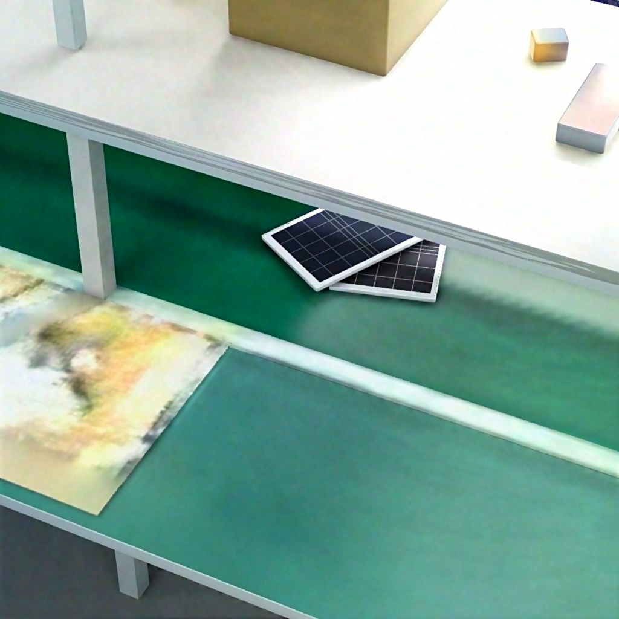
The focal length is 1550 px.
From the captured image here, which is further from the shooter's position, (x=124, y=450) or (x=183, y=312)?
(x=183, y=312)

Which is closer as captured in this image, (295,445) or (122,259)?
(295,445)

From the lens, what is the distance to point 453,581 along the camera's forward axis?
192.2cm

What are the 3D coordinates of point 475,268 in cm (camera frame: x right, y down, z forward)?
(25.3, -6.3, 236.6)

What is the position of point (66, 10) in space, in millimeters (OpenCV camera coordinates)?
(-310, -382, 1984)

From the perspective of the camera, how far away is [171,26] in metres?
2.069

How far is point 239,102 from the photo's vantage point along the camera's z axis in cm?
194.0

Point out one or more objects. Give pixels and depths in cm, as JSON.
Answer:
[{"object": "small block", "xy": [541, 51], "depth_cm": 199.3}, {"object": "flat rectangular block", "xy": [592, 119], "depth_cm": 186.5}]

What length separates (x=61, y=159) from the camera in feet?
8.419

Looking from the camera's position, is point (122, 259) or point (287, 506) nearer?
point (287, 506)

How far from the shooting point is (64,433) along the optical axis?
2103mm

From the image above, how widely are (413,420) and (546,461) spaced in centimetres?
18.9

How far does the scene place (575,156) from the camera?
1.858m

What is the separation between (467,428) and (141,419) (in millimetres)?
445

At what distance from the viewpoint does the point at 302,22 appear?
1985 mm

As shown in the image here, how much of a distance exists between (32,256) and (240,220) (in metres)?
0.328

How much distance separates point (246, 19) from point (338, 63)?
0.445 ft

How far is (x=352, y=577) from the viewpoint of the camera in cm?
192.7
